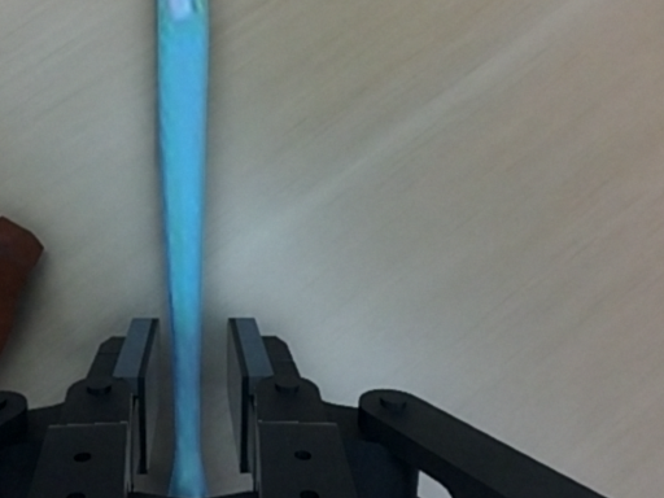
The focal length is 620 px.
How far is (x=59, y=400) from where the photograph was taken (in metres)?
0.153

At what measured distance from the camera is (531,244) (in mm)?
190

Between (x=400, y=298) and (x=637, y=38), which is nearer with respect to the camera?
(x=400, y=298)

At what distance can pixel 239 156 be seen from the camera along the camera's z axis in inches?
6.91

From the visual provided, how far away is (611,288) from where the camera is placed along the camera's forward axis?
0.193 meters

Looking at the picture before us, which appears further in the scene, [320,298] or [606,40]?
[606,40]

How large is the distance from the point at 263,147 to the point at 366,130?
0.100 ft

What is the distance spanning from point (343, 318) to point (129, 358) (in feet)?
0.217

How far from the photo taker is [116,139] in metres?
0.168

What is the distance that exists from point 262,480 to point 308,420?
2.6 cm

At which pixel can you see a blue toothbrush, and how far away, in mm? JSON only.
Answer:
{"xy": [179, 125], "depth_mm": 162}

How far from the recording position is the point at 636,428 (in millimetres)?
187

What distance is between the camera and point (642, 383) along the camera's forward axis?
18.9 centimetres

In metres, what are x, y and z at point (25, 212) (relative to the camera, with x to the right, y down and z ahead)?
(-0.086, -0.010, 0.159)

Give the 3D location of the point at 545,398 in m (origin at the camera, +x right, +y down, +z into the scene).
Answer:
(0.055, 0.040, 0.183)

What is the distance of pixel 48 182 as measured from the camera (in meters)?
0.162

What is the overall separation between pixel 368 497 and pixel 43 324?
9.6 cm
